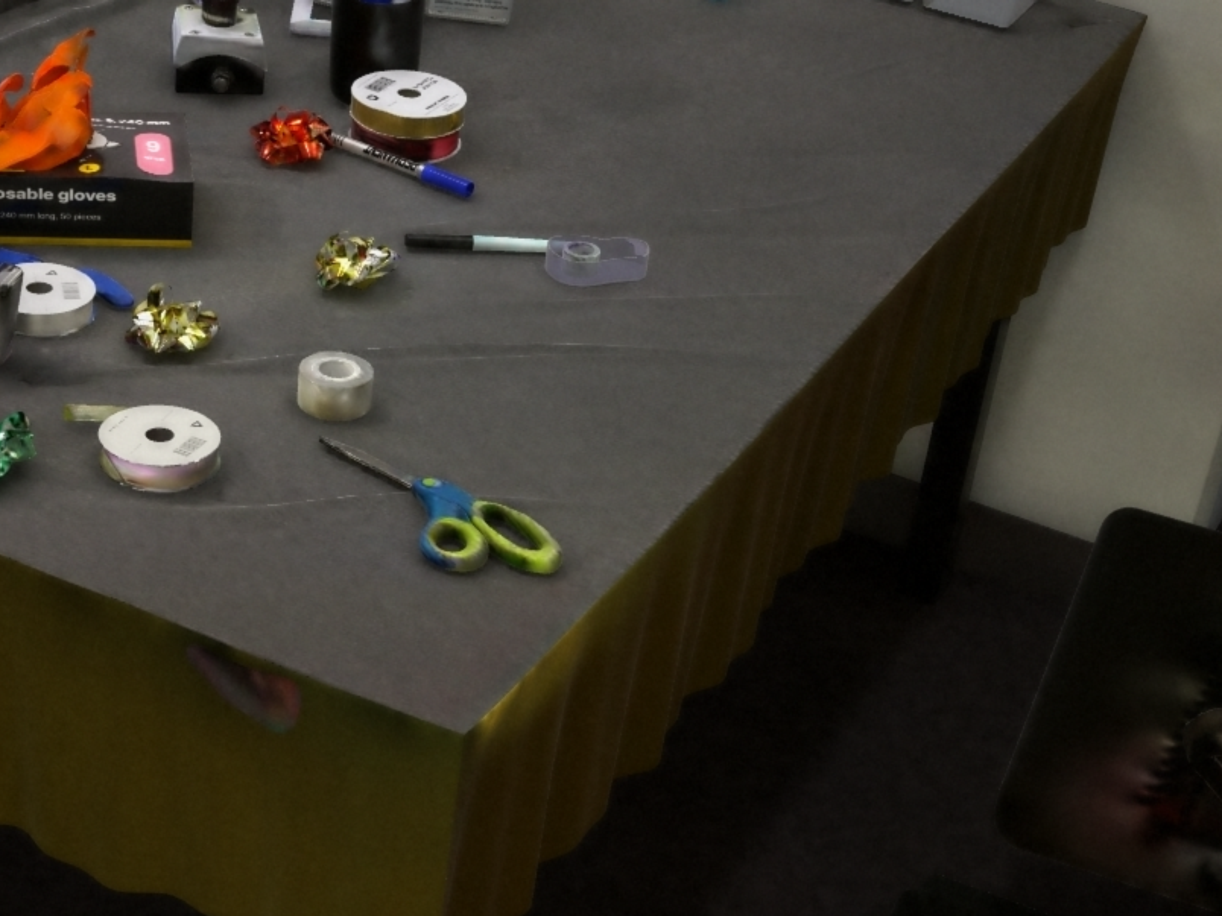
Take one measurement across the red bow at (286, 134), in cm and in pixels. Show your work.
True size ≈ 6.6 cm
Edges: (254, 137), (331, 132)
Apparent size = √((331 - 254)² + (137 - 132)²) = 77 px
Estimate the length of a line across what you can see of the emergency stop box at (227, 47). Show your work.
True size ≈ 8.3 cm
Edges: (170, 47), (264, 47)
Apparent size = 264 - 170 = 94 px
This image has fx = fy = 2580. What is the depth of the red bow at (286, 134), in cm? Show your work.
Depth = focal length × true size / apparent size = 2580 × 6.6 / 77 = 221.1 cm
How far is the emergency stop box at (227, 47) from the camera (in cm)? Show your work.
Depth = focal length × true size / apparent size = 2580 × 8.3 / 94 = 227.8 cm
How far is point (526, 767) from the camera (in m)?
1.68
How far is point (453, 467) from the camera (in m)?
1.80
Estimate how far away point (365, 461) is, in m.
1.78
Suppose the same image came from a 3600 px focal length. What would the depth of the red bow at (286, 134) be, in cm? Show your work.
Depth = focal length × true size / apparent size = 3600 × 6.6 / 77 = 308.6 cm
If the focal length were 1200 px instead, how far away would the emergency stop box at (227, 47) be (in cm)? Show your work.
Depth = focal length × true size / apparent size = 1200 × 8.3 / 94 = 106.0 cm
